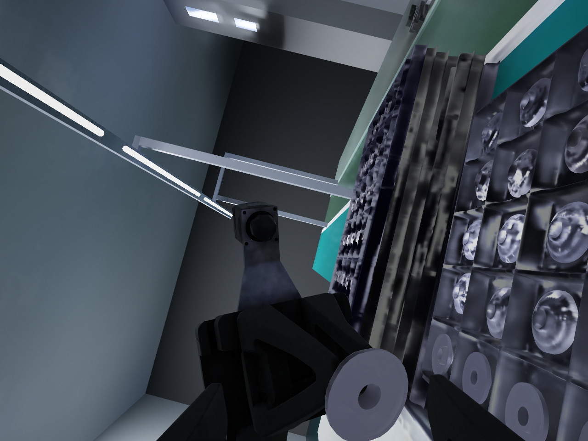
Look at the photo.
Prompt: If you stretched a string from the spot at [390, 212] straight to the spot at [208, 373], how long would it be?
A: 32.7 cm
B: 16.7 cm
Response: A

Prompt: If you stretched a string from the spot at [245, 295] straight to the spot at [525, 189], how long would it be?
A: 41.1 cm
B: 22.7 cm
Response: B

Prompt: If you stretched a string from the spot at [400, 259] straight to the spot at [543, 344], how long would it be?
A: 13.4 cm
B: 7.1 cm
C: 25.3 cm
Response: C

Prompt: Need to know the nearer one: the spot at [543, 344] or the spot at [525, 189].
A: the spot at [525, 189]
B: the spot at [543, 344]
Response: B

